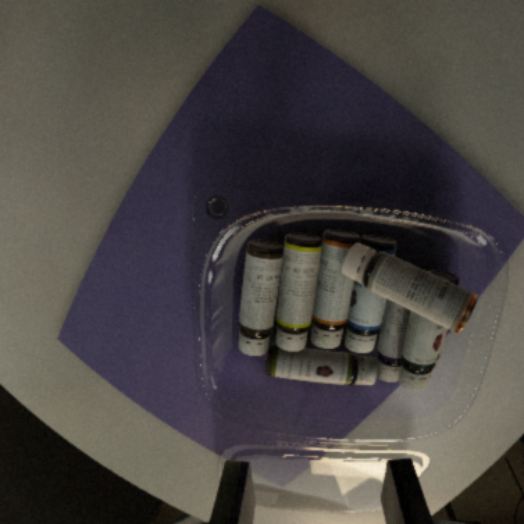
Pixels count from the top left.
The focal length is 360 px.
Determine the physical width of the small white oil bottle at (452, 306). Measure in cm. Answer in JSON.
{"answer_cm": 2.3}
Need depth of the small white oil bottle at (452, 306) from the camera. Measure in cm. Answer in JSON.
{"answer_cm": 17.7}
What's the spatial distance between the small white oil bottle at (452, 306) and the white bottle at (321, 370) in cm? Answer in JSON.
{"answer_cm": 10.6}
